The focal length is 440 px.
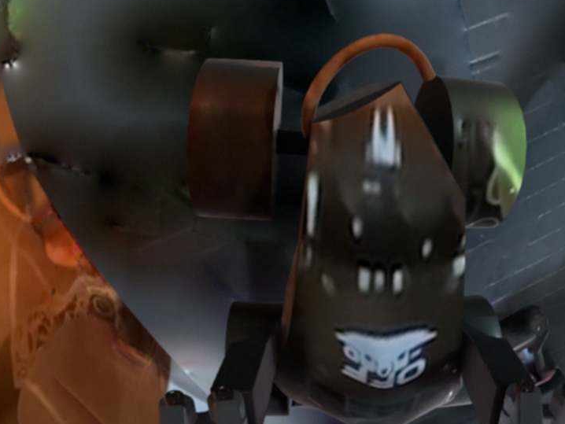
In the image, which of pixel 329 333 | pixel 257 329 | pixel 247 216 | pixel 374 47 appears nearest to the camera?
pixel 374 47

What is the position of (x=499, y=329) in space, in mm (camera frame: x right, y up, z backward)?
(104, -61, -197)

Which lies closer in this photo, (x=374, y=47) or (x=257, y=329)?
(x=374, y=47)

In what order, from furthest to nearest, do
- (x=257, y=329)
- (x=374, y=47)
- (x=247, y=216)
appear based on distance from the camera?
1. (x=257, y=329)
2. (x=247, y=216)
3. (x=374, y=47)

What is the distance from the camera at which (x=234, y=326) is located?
20.6 cm

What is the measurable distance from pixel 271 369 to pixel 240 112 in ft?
0.293

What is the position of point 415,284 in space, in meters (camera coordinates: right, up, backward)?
(0.039, -0.022, -0.126)

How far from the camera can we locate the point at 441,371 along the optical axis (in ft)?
0.456

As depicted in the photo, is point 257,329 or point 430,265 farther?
point 257,329

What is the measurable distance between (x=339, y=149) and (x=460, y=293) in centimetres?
5.9

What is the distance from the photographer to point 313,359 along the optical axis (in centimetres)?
14.2

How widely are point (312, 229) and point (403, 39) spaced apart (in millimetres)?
60

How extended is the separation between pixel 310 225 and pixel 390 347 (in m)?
0.045

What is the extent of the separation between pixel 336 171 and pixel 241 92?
44 mm

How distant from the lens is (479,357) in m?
0.126

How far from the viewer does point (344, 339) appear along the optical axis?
133mm

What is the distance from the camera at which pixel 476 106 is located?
140 millimetres

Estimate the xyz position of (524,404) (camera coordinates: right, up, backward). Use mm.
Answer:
(55, -48, -88)

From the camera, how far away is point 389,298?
0.417 feet

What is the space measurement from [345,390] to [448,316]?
1.71 inches

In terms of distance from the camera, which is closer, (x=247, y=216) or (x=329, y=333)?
(x=329, y=333)

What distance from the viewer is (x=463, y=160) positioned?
139 mm

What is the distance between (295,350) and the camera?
0.144m
